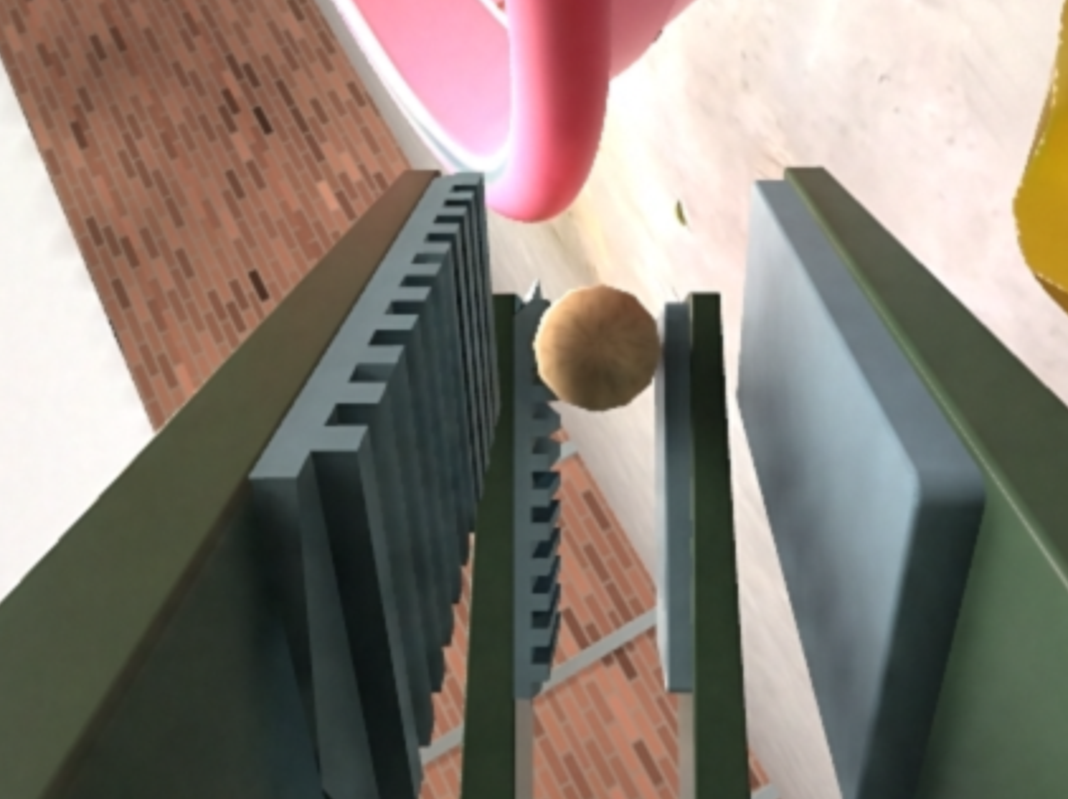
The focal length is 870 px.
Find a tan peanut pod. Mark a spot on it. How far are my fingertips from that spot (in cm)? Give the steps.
Where the fingertips would meet: pixel (612, 296), depth ≈ 8.2 cm
Tan peanut pod: pixel (605, 331), depth ≈ 8.5 cm
Forward = object depth − fingertip depth = 8.5 − 8.2 = 0.3 cm
Right of the fingertips ≈ -0.1 cm
Down from the fingertips ≈ 0.3 cm
Straight-line distance = √(forward² + right² + down²) = √(0.3² + (-0.1)² + 0.3²) = 0.4 cm
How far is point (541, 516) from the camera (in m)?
0.11
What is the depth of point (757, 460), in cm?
7.4
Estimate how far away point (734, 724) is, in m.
0.10
